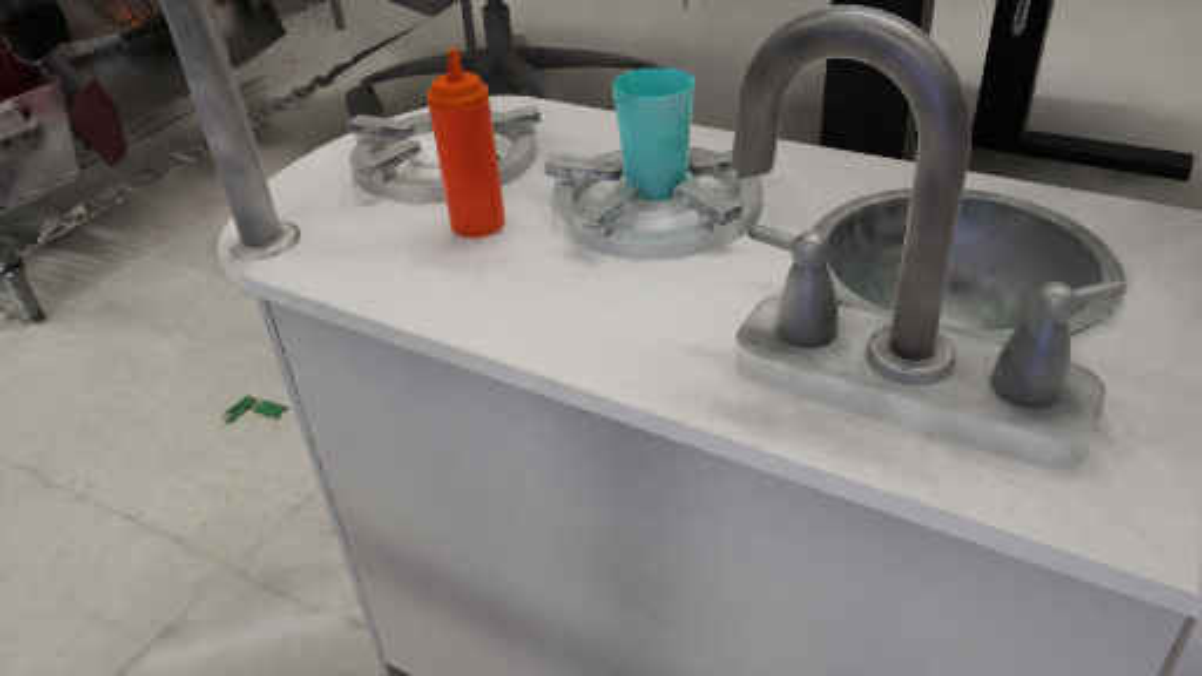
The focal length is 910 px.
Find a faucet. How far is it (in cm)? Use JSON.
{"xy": [949, 160], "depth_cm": 34.6}
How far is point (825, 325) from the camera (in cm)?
41.7
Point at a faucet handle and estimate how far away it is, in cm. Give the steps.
Position in the image: (1048, 341)
Edge pixels: (1012, 403), (1082, 286)
Size in pixels = √((1082 − 1012)² + (403 − 286)²) = 136 px
Real size ≈ 5.5 cm
Distance from the camera = focal length × real size ÷ size in pixels = 910 × 5.5 ÷ 136 = 36.8 cm
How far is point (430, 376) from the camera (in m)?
0.505
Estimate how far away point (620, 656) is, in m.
0.562
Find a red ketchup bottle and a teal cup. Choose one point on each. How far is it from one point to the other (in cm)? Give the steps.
Red ketchup bottle: at (477, 156), depth ≈ 52.5 cm
Teal cup: at (644, 134), depth ≈ 52.7 cm
Gap across the image ≈ 9.7 cm
Depth gap = 52.7 − 52.5 = 0.2 cm
Distance = √(gap across the image² + depth gap²) = √(9.7² + 0.2²) = 9.7 cm
